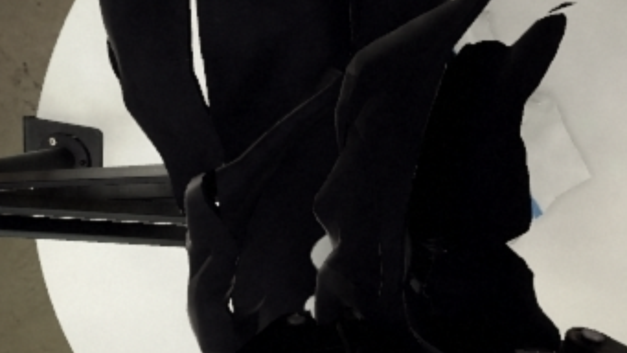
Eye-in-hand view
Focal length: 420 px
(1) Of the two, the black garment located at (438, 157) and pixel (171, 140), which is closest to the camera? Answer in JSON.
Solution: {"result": "black garment located at (438, 157)"}
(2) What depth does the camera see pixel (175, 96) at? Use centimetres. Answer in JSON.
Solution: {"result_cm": 16.4}
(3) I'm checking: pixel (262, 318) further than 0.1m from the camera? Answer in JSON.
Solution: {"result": true}
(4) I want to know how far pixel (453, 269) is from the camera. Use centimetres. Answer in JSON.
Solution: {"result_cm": 12.0}
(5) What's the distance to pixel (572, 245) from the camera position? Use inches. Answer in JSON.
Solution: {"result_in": 18.0}
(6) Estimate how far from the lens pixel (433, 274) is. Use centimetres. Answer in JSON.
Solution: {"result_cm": 11.9}
